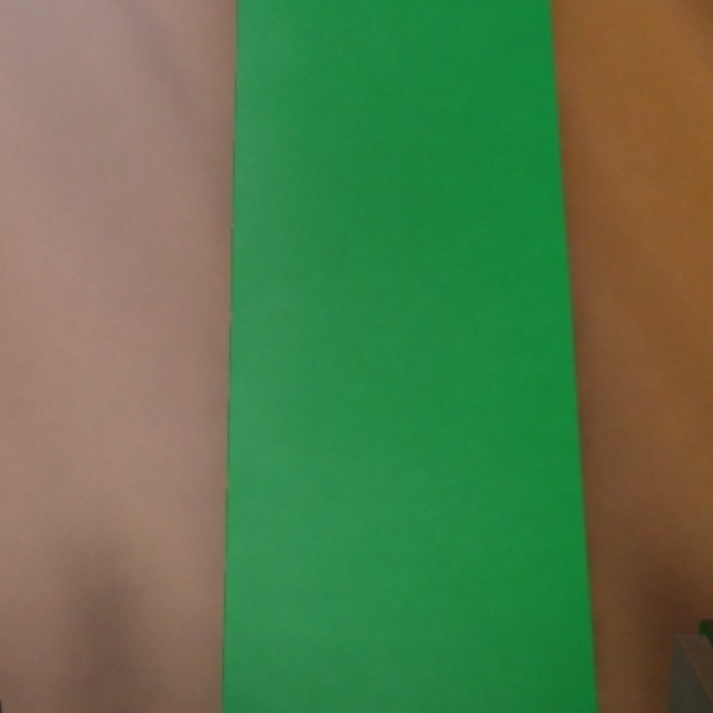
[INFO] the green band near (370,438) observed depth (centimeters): 15.0
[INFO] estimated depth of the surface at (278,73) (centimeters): 15.7
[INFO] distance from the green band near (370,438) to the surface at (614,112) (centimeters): 6.4
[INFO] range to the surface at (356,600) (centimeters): 14.7
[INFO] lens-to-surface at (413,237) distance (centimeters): 15.4
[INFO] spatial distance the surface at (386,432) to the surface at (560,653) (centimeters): 3.7
